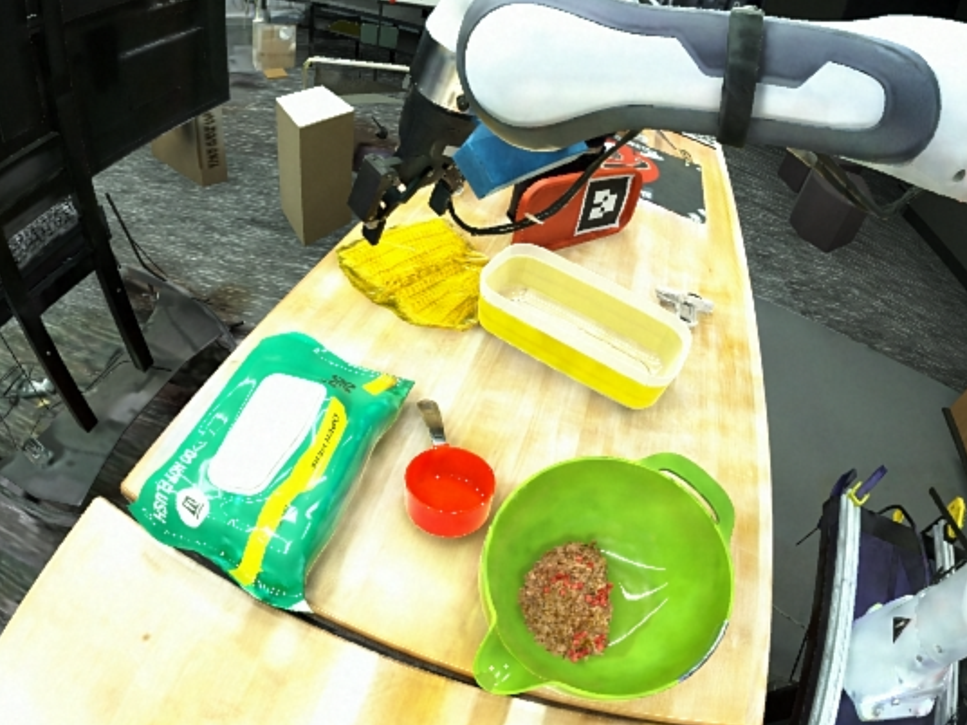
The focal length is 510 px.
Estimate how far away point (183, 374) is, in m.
1.532
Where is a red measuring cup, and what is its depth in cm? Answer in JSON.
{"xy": [439, 477], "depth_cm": 43.1}
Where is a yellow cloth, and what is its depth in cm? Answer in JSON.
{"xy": [441, 278], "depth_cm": 63.6}
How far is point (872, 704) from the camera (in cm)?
38.4
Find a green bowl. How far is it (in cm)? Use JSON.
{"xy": [648, 552], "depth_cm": 38.2}
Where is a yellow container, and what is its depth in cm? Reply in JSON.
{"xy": [652, 347], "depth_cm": 58.8}
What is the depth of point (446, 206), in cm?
54.0
